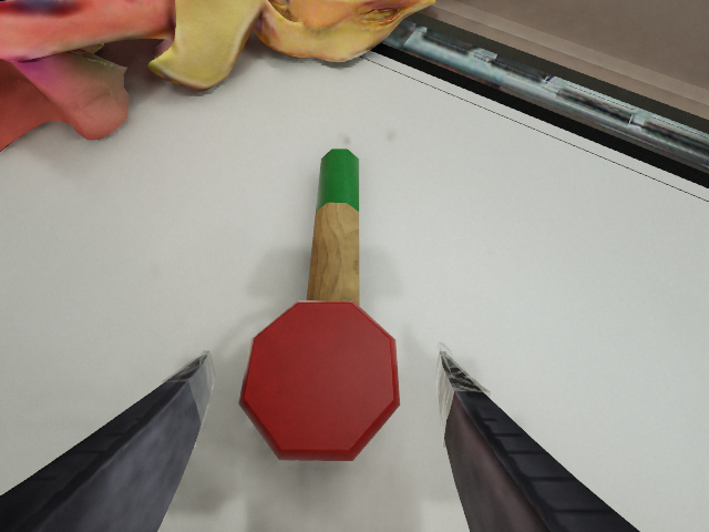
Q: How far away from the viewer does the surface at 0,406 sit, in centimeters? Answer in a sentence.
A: Seen from the camera, the surface at 0,406 lies at a depth of 14 cm.
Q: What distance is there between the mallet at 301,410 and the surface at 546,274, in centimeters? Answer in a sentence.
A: In the real scene, the mallet at 301,410 and the surface at 546,274 are separated by 15 cm, point to point.
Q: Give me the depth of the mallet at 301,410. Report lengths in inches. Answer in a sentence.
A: The mallet at 301,410 lies at roughly 3 in from the camera.
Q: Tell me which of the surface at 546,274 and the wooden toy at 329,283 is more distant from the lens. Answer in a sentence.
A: Of the surface at 546,274 and the wooden toy at 329,283, the one sitting further away is the surface at 546,274.
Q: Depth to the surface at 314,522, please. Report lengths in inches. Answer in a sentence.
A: Looking through the camera, the surface at 314,522 is about 5 in away.
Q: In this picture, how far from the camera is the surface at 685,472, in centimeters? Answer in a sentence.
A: Looking through the camera, the surface at 685,472 is about 14 cm away.
